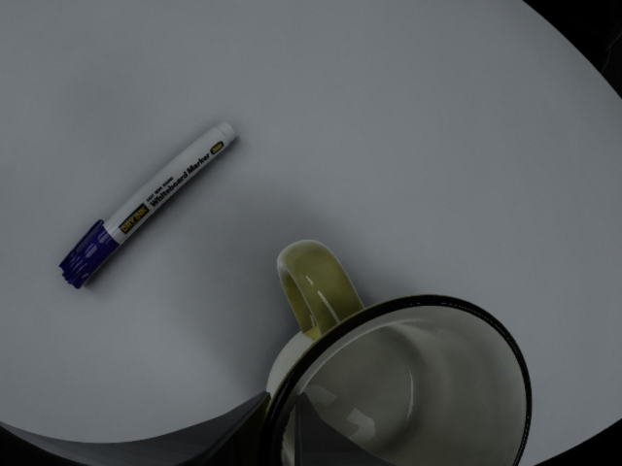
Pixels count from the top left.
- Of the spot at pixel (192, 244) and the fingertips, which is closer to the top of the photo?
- The spot at pixel (192, 244)
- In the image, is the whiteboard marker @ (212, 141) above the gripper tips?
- Yes
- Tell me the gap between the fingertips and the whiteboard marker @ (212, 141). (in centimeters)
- About 13.8 centimeters
